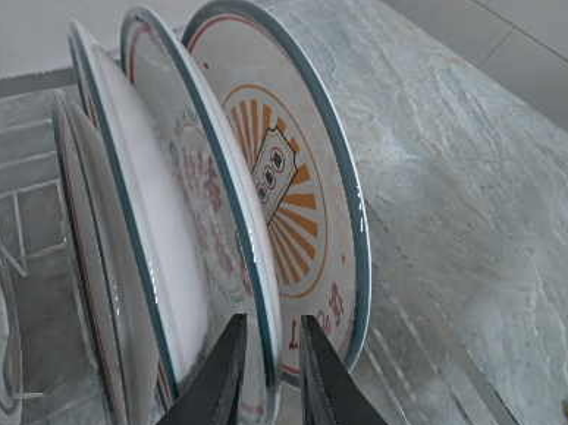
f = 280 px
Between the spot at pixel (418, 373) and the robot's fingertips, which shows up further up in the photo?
the robot's fingertips
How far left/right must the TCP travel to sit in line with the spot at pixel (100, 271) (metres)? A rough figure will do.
left: 0.13
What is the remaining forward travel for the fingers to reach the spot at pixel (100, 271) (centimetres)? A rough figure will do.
9
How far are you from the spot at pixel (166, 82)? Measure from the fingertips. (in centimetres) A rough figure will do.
13
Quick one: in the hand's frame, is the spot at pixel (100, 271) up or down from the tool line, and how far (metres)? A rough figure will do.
down: 0.06
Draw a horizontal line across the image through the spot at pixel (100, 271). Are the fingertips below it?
yes
